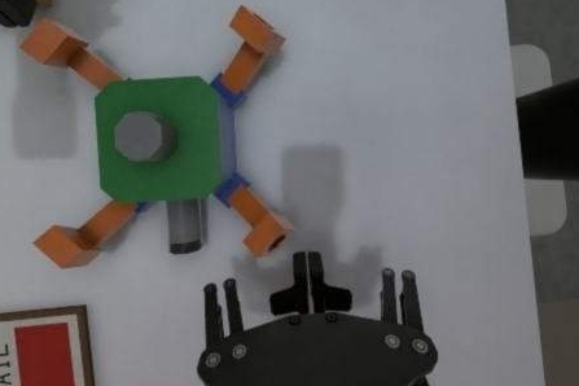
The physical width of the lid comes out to 0.071 metres.
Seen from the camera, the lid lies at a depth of 0.159 metres.
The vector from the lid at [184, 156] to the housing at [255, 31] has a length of 0.080 metres.
